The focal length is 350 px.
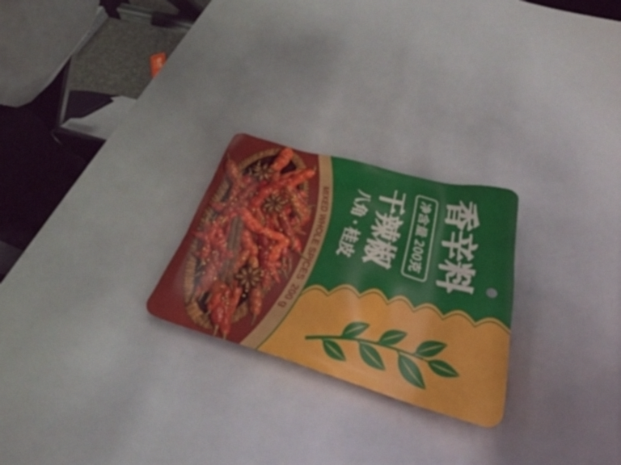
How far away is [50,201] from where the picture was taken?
58.1cm

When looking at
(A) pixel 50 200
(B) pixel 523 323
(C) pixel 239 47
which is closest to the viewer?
(B) pixel 523 323

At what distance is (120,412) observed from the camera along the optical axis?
0.713 feet

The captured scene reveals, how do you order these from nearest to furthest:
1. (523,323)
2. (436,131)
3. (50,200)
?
(523,323) → (436,131) → (50,200)

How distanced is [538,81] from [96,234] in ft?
1.380

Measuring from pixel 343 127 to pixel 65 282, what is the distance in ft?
0.822

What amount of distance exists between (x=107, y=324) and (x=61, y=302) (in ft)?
0.126

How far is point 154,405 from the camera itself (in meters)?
0.219

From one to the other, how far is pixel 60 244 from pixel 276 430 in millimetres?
207

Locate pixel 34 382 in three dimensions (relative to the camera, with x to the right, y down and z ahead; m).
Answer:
(-0.175, 0.095, 0.223)

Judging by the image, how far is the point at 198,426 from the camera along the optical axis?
215mm

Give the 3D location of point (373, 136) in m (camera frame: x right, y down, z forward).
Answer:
(0.056, -0.086, 0.313)

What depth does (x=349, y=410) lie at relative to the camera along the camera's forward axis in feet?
0.721

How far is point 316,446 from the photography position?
8.32 inches

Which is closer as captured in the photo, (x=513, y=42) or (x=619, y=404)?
(x=619, y=404)

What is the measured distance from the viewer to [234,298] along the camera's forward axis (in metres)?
0.236

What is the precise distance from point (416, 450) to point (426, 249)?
12.7cm

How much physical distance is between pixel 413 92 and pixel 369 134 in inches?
2.74

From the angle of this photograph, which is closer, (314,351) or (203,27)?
(314,351)

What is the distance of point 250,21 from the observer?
1.238ft

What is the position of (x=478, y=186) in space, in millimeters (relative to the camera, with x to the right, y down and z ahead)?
(127, -35, 267)

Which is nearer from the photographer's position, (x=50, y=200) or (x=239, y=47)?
(x=239, y=47)

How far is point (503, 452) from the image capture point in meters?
0.212
